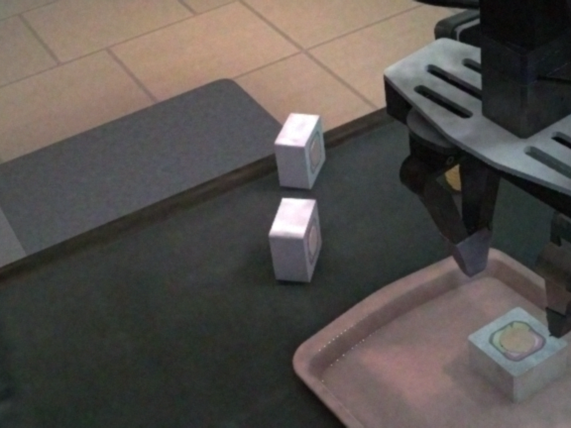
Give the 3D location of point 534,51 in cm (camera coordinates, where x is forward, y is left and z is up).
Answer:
(44.7, -10.1, 6.6)

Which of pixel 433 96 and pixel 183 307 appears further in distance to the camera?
pixel 183 307

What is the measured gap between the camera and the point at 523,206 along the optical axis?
0.692 meters

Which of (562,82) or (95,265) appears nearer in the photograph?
(562,82)

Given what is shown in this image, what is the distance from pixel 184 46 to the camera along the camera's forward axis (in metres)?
2.453

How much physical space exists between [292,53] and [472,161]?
6.057 feet

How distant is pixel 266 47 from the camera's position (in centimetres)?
240.7

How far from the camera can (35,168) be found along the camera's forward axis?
2132 millimetres

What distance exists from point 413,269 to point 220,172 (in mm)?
1411

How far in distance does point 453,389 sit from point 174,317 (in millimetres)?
173

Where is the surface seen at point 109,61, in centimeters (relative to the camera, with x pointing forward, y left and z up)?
(243.7, 39.5, 34.2)

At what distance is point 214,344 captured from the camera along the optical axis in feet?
2.057

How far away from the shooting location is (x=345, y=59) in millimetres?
2325

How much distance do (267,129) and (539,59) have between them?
5.591 feet

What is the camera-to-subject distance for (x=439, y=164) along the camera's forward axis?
0.527 m

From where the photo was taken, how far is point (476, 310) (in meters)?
0.622

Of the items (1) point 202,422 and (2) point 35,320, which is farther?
(2) point 35,320
